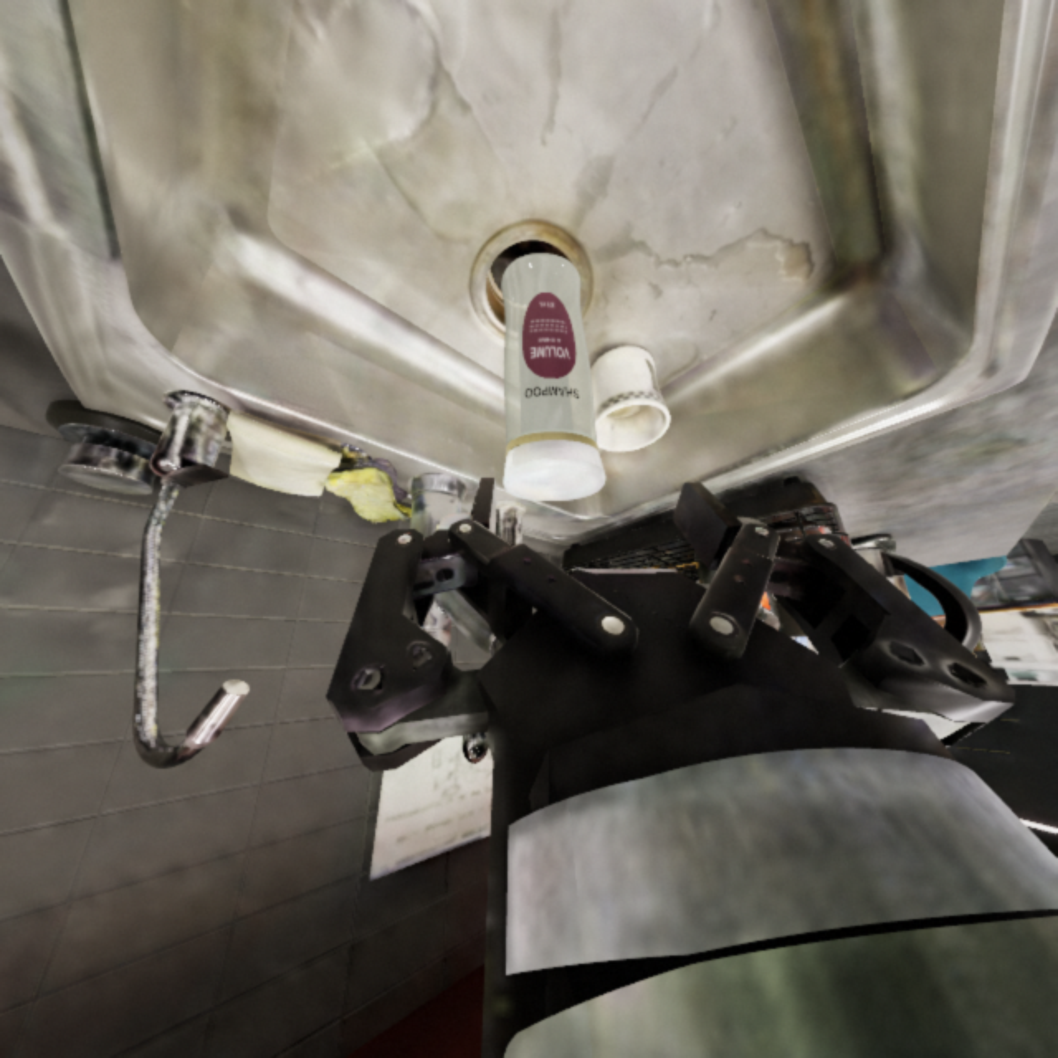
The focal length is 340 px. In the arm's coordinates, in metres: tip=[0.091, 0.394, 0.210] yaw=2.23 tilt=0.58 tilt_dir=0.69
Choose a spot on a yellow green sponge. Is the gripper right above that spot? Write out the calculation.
Yellow green sponge: pixel (377, 475)
Where the gripper would land: (554, 199)
Offset right in the image: about -0.165 m
Offset up in the image: about -0.148 m
Image right, in the arm's axes = (cos(yaw), sin(yaw)) = (cos(2.23), sin(2.23)) = (-0.612, 0.790)
Image up, in the arm's axes = (-sin(yaw), cos(yaw)) = (-0.790, -0.612)
Move = offset right * image right + offset up * image up = -0.165 * (-0.612, 0.790) + (-0.148) * (-0.790, -0.612) = (0.218, -0.040) m
New position = tip + move = (0.091, 0.394) + (0.218, -0.040) = (0.309, 0.354) m
Length of the move = sqrt(0.218^2 + (-0.040)^2) = 0.222 m
Lined up (within 0.02 m)? 0.222 >= 0.02, so no
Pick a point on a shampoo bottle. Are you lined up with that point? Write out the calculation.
Shampoo bottle: pixel (546, 319)
Where the gripper would land: (554, 199)
Offset right in the image: about -0.007 m
Offset up in the image: about -0.031 m
Image right, in the arm's axes = (cos(yaw), sin(yaw)) = (cos(2.23), sin(2.23)) = (-0.612, 0.790)
Image up, in the arm's axes = (-sin(yaw), cos(yaw)) = (-0.790, -0.612)
Move = offset right * image right + offset up * image up = -0.007 * (-0.612, 0.790) + (-0.031) * (-0.790, -0.612) = (0.029, 0.013) m
New position = tip + move = (0.091, 0.394) + (0.029, 0.013) = (0.120, 0.407) m
Length of the move = sqrt(0.029^2 + 0.013^2) = 0.032 m
Lined up (within 0.02 m)? 0.032 >= 0.02, so no
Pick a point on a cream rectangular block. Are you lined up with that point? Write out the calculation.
Cream rectangular block: pixel (258, 453)
Where the gripper would land: (554, 199)
Offset right in the image: about -0.239 m
Offset up in the image: about -0.094 m
Image right, in the arm's axes = (cos(yaw), sin(yaw)) = (cos(2.23), sin(2.23)) = (-0.612, 0.790)
Image up, in the arm's axes = (-sin(yaw), cos(yaw)) = (-0.790, -0.612)
Move = offset right * image right + offset up * image up = -0.239 * (-0.612, 0.790) + (-0.094) * (-0.790, -0.612) = (0.221, -0.131) m
New position = tip + move = (0.091, 0.394) + (0.221, -0.131) = (0.312, 0.263) m
Length of the move = sqrt(0.221^2 + (-0.131)^2) = 0.257 m
Lined up (within 0.02 m)? 0.257 >= 0.02, so no
